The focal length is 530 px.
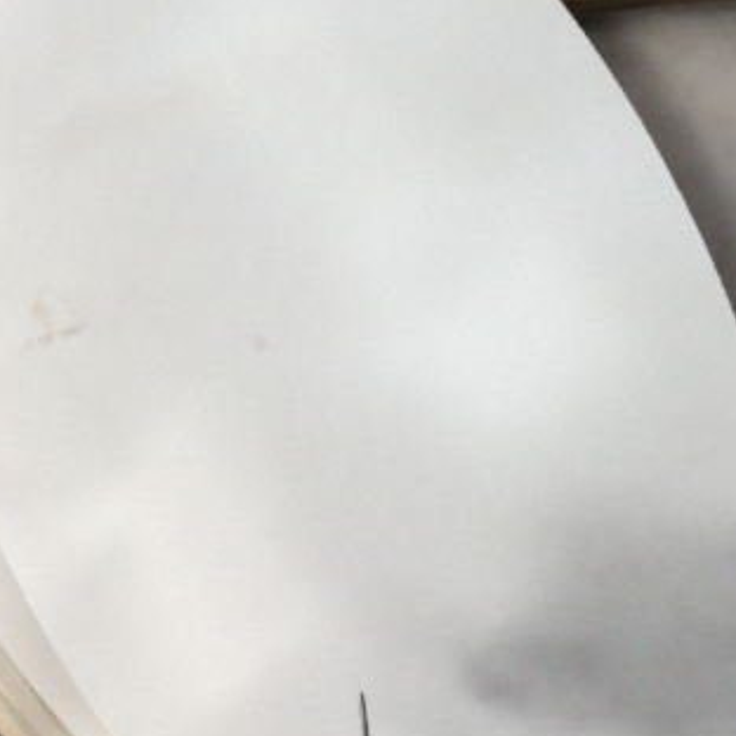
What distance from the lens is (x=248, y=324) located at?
0.528ft

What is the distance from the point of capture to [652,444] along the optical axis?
0.108 m

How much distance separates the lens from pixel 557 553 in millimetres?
124

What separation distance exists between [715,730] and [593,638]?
0.055 meters

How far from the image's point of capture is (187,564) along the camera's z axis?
0.207 meters

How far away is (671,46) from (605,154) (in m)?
0.102

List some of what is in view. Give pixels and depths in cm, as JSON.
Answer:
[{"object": "large white board", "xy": [414, 477], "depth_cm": 14.2}]

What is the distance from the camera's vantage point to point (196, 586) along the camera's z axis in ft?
0.681

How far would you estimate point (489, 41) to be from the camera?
0.108 metres

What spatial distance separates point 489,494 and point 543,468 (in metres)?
0.017

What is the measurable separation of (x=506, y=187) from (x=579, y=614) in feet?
0.367

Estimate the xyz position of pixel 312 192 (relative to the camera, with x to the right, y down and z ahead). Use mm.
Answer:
(-16, -49, 141)

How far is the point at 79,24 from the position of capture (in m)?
0.185

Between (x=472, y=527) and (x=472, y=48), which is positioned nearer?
(x=472, y=48)

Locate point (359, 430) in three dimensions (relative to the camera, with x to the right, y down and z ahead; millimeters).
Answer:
(-2, 18, 148)

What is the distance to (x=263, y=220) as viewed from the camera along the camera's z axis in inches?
5.94

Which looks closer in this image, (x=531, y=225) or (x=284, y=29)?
(x=531, y=225)
